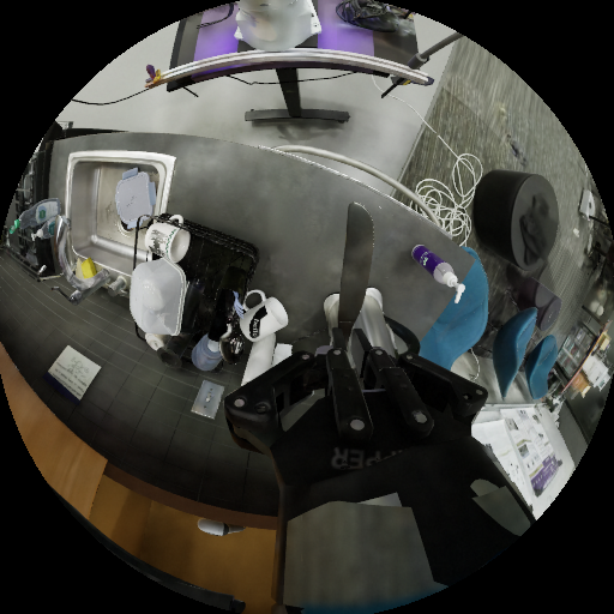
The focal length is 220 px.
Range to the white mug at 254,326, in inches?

Approximately 21.4 in.

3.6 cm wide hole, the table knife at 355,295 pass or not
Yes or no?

Yes

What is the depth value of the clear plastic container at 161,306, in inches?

Roughly 15.2 in.

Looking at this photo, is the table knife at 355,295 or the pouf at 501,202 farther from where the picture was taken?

I'd go with the pouf.

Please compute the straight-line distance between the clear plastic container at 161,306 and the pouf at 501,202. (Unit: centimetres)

That's roughly 175.1 cm.

